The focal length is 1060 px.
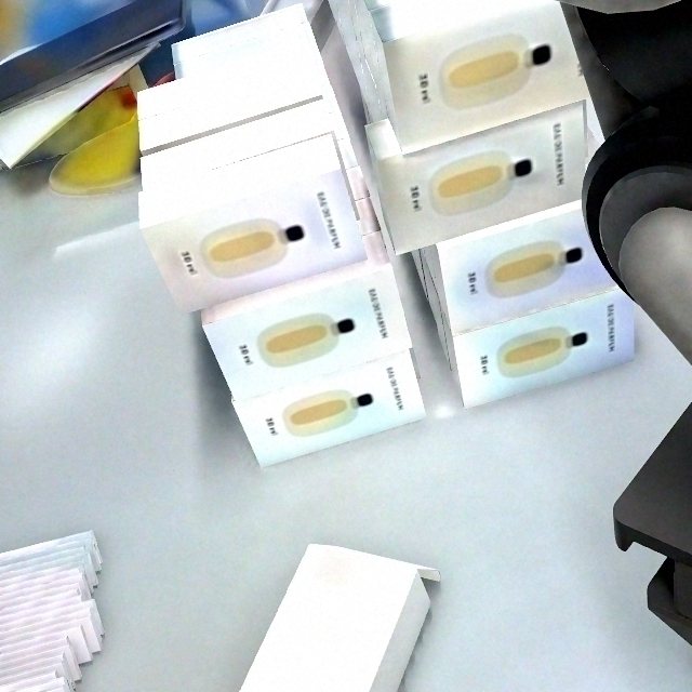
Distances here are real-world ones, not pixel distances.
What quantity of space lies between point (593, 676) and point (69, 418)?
1.084 feet

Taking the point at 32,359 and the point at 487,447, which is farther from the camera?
the point at 32,359

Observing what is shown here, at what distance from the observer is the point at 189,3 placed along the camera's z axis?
0.84m

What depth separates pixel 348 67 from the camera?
0.82m

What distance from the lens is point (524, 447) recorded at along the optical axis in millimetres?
512

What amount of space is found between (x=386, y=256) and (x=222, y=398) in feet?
0.52

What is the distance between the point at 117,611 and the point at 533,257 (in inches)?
10.10

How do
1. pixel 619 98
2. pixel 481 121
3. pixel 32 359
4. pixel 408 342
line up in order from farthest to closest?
pixel 32 359 → pixel 408 342 → pixel 481 121 → pixel 619 98

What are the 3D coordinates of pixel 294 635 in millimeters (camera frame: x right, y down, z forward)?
(-21, 118, 431)

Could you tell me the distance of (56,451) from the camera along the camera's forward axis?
59.1 centimetres

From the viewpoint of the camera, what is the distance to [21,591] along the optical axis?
50.4 centimetres

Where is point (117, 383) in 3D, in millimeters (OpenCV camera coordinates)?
(-134, 22, 620)

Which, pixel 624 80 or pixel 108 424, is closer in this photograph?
pixel 624 80

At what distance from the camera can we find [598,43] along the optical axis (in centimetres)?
20.4

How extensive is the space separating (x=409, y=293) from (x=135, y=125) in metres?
0.30

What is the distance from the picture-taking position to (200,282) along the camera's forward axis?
0.47 m

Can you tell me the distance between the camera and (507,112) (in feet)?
1.42
